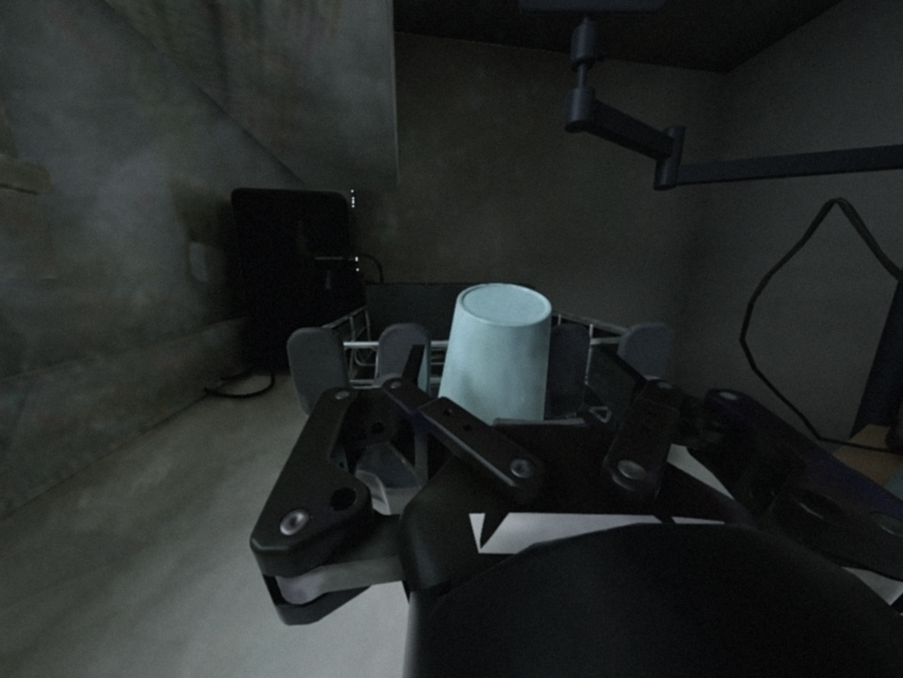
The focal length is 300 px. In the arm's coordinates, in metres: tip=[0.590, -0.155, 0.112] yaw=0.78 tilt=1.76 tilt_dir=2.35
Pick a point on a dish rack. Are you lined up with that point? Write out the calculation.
Dish rack: pixel (308, 370)
Going straight down, the gripper lands at: (501, 402)
Gap right in the image: about -0.132 m
Gap up in the image: about 0.037 m
Image right, in the arm's axes = (cos(yaw), sin(yaw)) = (cos(0.78), sin(0.78)) = (0.711, 0.703)
Image up, in the arm's axes = (-sin(yaw), cos(yaw)) = (-0.703, 0.711)
Move = gap right * image right + gap up * image up = -0.132 * (0.711, 0.703) + 0.037 * (-0.703, 0.711) = (-0.120, -0.066) m
New position = tip + move = (0.590, -0.155) + (-0.120, -0.066) = (0.470, -0.221) m
Length of the move = sqrt((-0.120)^2 + (-0.066)^2) = 0.137 m
Lined up (within 0.02 m)? 0.137 >= 0.02, so no
